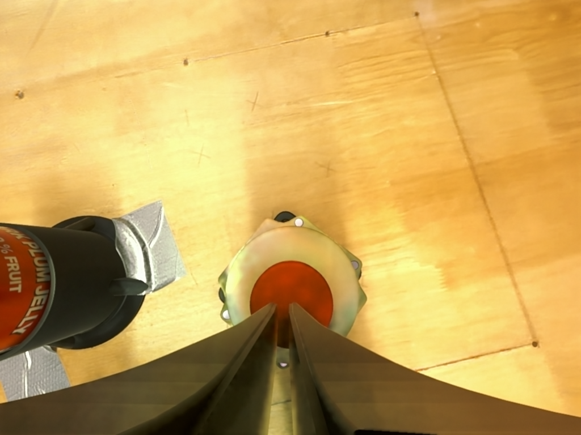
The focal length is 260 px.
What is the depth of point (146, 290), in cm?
20.5
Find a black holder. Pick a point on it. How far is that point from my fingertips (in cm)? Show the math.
Where the fingertips would meet: pixel (283, 312), depth: about 9.4 cm
Black holder: pixel (104, 305), depth: about 18.3 cm
Ahead = object depth - fingertip depth = 18.3 - 9.4 = 8.9 cm
Right of the fingertips: about -13.1 cm
Down from the fingertips: about 2.8 cm
Total distance = sqrt(ahead^2 + right^2 + down^2) = sqrt(8.9^2 + (-13.1)^2 + 2.8^2) = 16.1 cm
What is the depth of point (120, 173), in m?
0.22
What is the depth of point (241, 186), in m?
0.22
